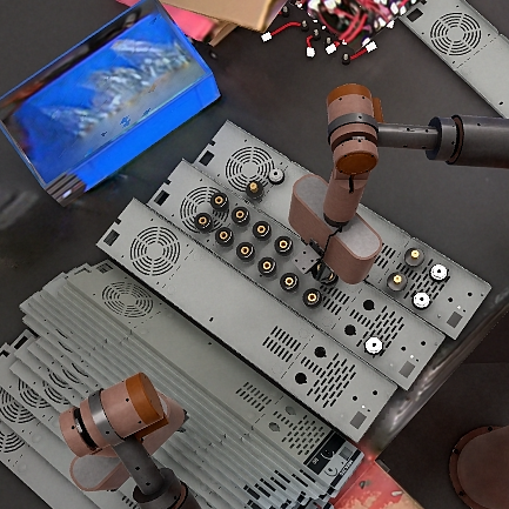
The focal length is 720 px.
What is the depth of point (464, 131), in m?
0.830
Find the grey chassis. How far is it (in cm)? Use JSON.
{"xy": [448, 321], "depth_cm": 112.5}
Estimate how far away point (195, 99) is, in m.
1.262
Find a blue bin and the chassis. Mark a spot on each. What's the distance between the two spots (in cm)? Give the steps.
Blue bin: pixel (119, 66), depth ~ 126.9 cm
Chassis: pixel (159, 335), depth ~ 114.1 cm
Gap in the image plane ~ 47.6 cm
Depth gap = 126.9 - 114.1 = 12.8 cm
Distance = sqrt(gap in the image plane**2 + depth gap**2) = sqrt(47.6**2 + 12.8**2) = 49.3 cm
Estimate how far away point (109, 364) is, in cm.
114.4
